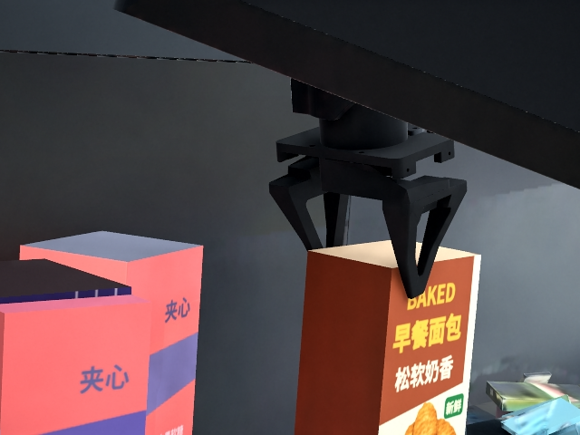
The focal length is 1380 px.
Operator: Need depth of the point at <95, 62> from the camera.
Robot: 102 cm.
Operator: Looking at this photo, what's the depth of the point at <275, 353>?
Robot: 118 cm.
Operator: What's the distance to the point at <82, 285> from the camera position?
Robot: 80 cm.
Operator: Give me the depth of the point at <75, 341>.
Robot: 74 cm.
